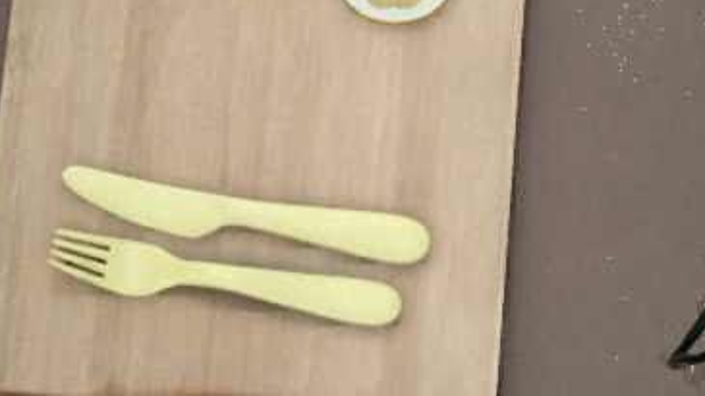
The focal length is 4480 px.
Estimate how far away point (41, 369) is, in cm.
202.4
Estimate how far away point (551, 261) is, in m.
2.063
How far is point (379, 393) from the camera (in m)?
2.019
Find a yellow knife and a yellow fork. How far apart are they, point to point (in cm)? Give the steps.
Yellow knife: pixel (391, 234), depth ≈ 204.3 cm
Yellow fork: pixel (288, 288), depth ≈ 203.1 cm
Difference across the image ≈ 5.2 cm
Depth difference = 204.3 - 203.1 = 1.2 cm
Total distance = sqrt(difference across the image^2 + depth difference^2) = sqrt(5.2^2 + 1.2^2) = 5.3 cm
